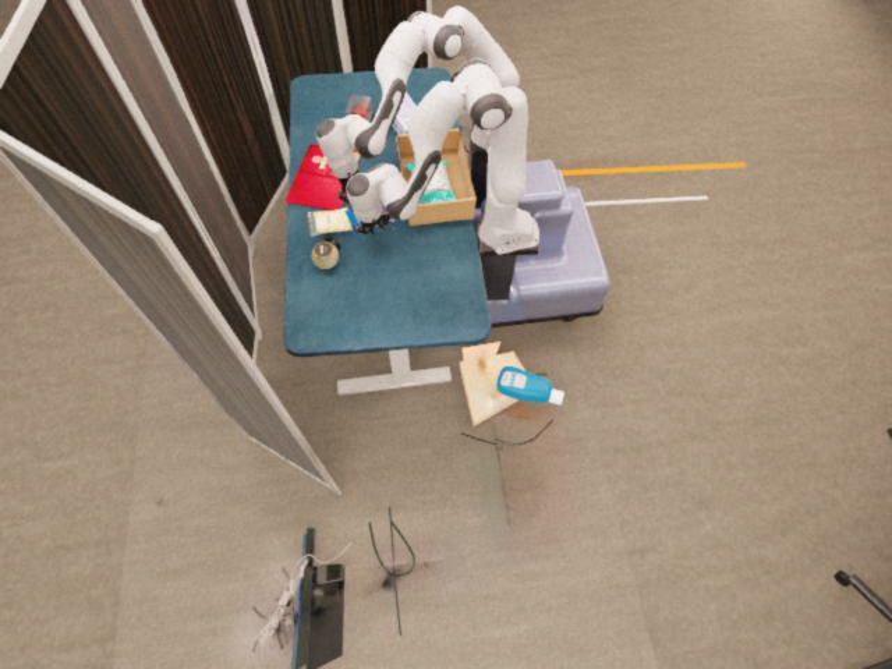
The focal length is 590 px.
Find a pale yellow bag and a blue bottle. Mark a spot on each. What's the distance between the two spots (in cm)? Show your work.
Pale yellow bag: pixel (329, 223), depth ≈ 221.1 cm
Blue bottle: pixel (521, 383), depth ≈ 258.2 cm
Difference in the image plane ≈ 99.1 cm
Depth difference = 258.2 - 221.1 = 37.1 cm
Total distance = √(difference in the image plane² + depth difference²) = √(99.1² + 37.1²) = 105.8 cm
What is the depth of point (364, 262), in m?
2.16
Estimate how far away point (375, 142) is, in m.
1.85
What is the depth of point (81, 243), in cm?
139.4
